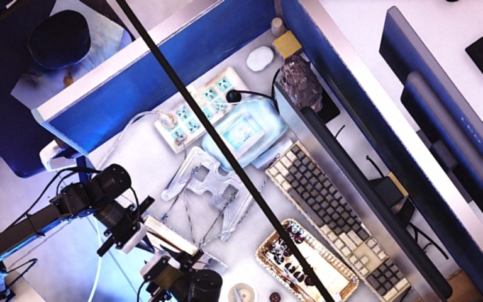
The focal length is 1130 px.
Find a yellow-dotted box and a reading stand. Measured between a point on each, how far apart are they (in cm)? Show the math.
Yellow-dotted box: at (283, 44), depth ≈ 276.7 cm
Reading stand: at (210, 182), depth ≈ 274.5 cm
Gap in the image plane ≈ 38.3 cm
Depth gap = 276.7 - 274.5 = 2.2 cm
Total distance = √(gap in the image plane² + depth gap²) = √(38.3² + 2.2²) = 38.4 cm
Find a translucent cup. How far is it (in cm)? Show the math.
Pixel: (230, 295)
Edge pixels: (223, 290), (255, 290)
Size in the image = 255 - 223 = 32 px
Actual size ≈ 7.8 cm
Depth = focal length · actual size / size in the image = 1130 · 7.8 / 32 = 275.4 cm
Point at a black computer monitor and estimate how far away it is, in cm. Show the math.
Pixel: (367, 203)
Edge pixels: (306, 106), (452, 294)
Size in the image = √((452 - 306)² + (294 - 106)²) = 238 px
Actual size ≈ 49.3 cm
Depth = focal length · actual size / size in the image = 1130 · 49.3 / 238 = 234.1 cm
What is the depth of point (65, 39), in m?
2.990
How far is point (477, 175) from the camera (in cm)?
228.7
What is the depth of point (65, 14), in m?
3.001
